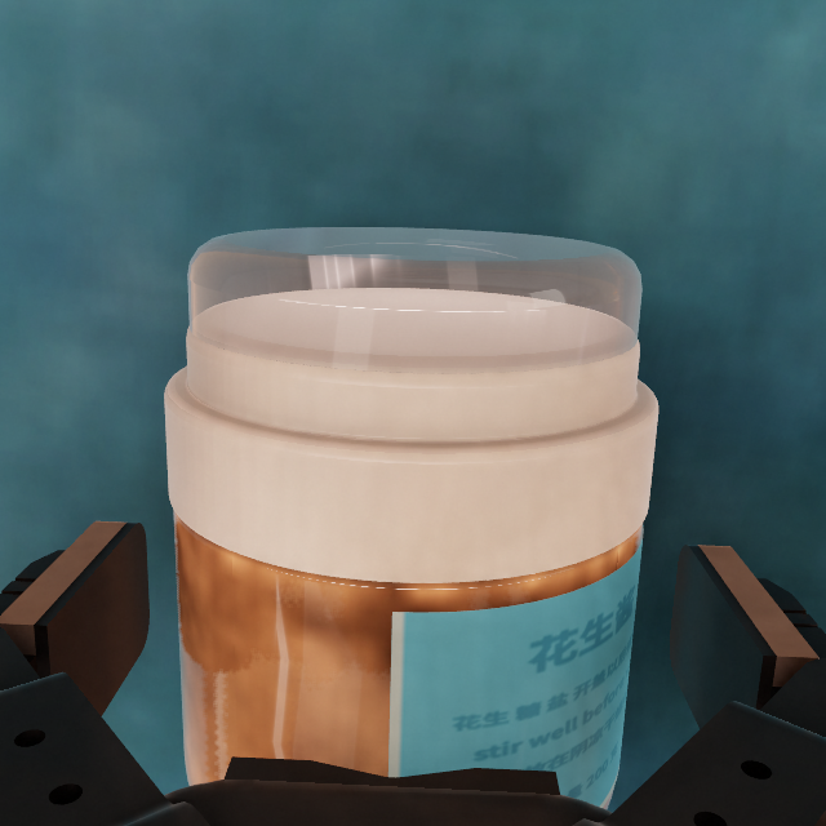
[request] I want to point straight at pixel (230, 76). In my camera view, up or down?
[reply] up
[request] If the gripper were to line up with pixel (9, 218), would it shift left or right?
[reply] left
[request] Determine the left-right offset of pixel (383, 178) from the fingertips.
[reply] 6mm left
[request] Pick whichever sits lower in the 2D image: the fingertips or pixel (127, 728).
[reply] pixel (127, 728)
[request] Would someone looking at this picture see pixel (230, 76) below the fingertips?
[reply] no
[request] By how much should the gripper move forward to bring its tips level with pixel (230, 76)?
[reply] 29mm
